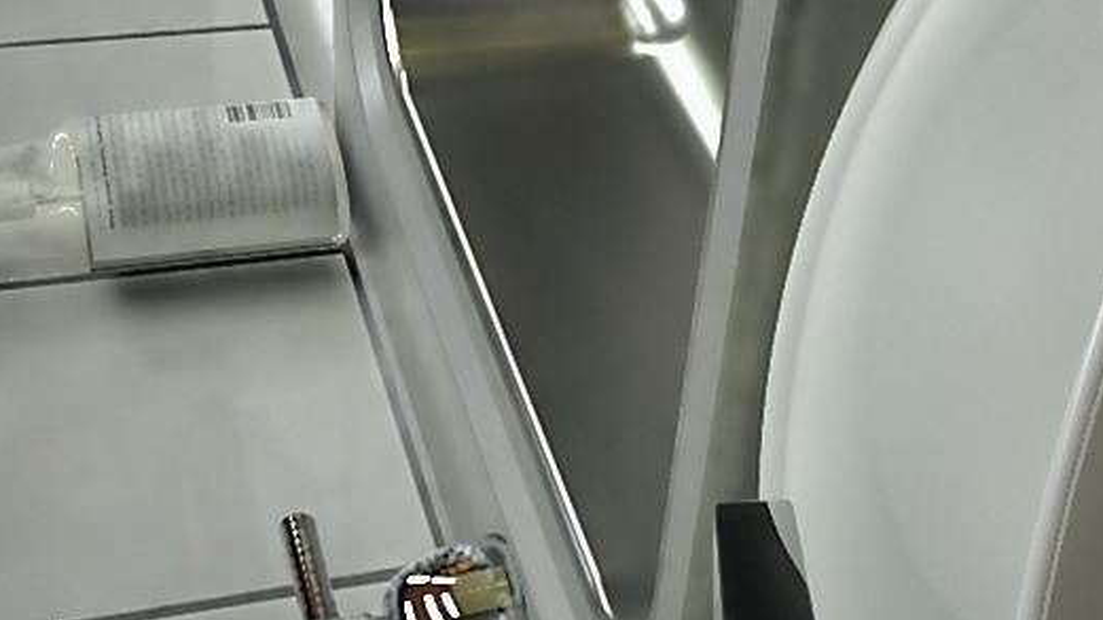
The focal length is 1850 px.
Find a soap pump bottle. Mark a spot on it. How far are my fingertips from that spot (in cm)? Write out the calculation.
Where the fingertips would meet: at (961, 595), depth: about 17.0 cm
Soap pump bottle: at (24, 202), depth: about 75.4 cm
Forward = object depth - fingertip depth = 75.4 - 17.0 = 58.4 cm
Right of the fingertips: about -29.1 cm
Down from the fingertips: about -8.9 cm
Distance = sqrt(forward^2 + right^2 + down^2) = sqrt(58.4^2 + (-29.1)^2 + (-8.9)^2) = 65.9 cm
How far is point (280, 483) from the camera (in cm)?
72.3
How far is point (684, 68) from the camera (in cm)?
70.7
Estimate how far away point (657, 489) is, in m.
0.546
